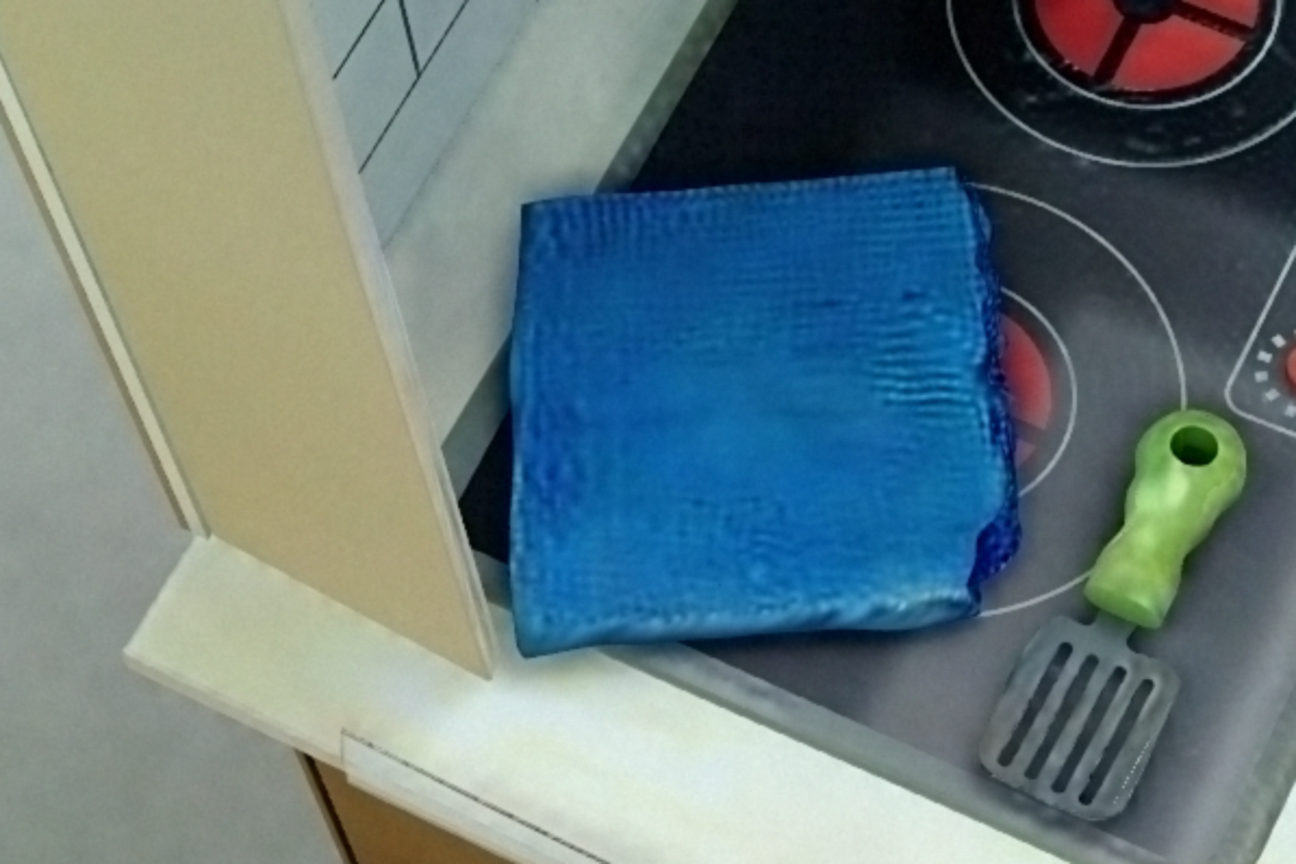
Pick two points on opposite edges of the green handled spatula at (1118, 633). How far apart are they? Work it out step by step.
Real span ≈ 8.9 cm
Edge pixels: (1039, 799), (1221, 419)
Span in the image = √((1221 - 1039)² + (799 - 419)²) = 421 px
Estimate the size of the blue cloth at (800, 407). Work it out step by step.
Real span ≈ 10.7 cm
Edge pixels: (512, 430), (1008, 392)
Span in the image = √((1008 - 512)² + (430 - 392)²) = 497 px
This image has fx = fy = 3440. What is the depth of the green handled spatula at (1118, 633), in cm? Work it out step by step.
Depth = focal length · real span / span in the image = 3440 · 8.9 / 421 = 72.7 cm
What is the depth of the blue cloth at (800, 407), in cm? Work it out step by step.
Depth = focal length · real span / span in the image = 3440 · 10.7 / 497 = 74.1 cm
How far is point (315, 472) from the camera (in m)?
0.666
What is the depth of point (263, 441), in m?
0.667
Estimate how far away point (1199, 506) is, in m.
0.715
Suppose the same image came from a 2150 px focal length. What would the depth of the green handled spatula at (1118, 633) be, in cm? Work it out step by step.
Depth = focal length · real span / span in the image = 2150 · 8.9 / 421 = 45.5 cm
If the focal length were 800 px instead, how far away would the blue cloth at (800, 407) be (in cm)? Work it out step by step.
Depth = focal length · real span / span in the image = 800 · 10.7 / 497 = 17.2 cm
